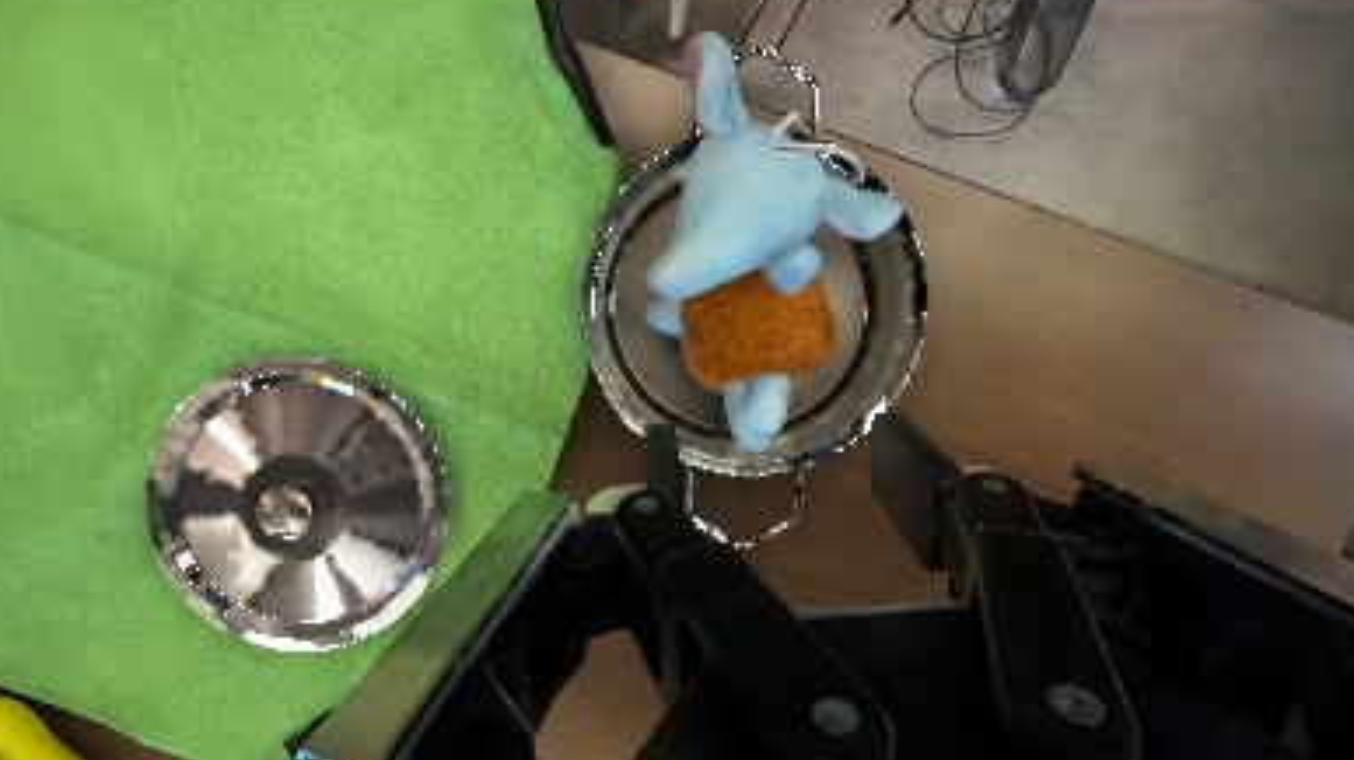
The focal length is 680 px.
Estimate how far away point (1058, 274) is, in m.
0.224
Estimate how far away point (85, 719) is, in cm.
23.3
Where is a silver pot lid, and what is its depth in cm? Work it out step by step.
Pixel: (316, 530)
Edges: (143, 504), (447, 504)
Span in pixels = 447 - 143 = 304 px
True span ≈ 9.8 cm
Depth = focal length · true span / span in pixels = 680 · 9.8 / 304 = 21.9 cm
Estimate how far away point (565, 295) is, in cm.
22.0
